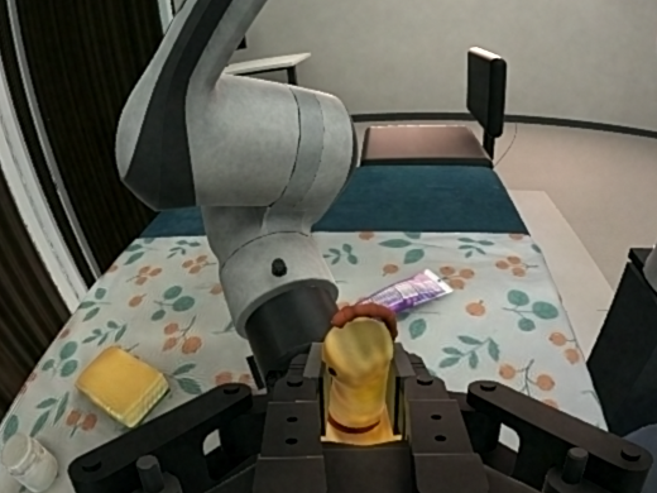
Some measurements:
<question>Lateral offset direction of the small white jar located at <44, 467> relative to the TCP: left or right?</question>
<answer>Looks like left.</answer>
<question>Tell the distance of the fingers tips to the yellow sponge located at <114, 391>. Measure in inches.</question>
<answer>Roughly 13.6 in.</answer>
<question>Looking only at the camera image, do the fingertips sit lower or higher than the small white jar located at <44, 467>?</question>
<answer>The fingertips are higher in the camera image.</answer>
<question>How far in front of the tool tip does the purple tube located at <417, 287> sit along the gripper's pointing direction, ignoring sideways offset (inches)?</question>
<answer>Estimated 12.9 in.</answer>
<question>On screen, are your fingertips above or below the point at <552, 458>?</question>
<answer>The fingertips appear above the point at <552, 458> in the photo.</answer>
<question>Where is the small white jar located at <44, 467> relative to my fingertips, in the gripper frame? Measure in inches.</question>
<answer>In the end effector's own frame, reaching the small white jar located at <44, 467> takes a move of 12.6 in to the left, 6.8 in down and 4.6 in forward.</answer>
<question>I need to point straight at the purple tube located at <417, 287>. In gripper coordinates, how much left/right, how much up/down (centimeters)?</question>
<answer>It's 8.2 cm to the right and 3.1 cm down in the gripper's frame.</answer>
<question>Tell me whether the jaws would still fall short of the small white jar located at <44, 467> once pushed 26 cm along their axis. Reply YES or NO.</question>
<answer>NO</answer>
